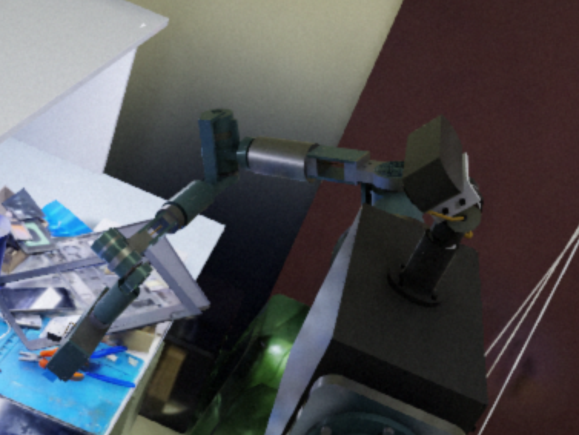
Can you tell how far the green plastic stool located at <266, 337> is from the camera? Around 2.09 m.
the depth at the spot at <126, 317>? Around 1.44 m.
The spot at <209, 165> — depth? Around 1.38 m.
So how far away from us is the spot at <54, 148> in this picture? Around 1.97 m.
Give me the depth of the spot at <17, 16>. Around 1.48 m.
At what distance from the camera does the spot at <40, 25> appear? Around 1.48 m.
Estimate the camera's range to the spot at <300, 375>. Around 0.86 m.
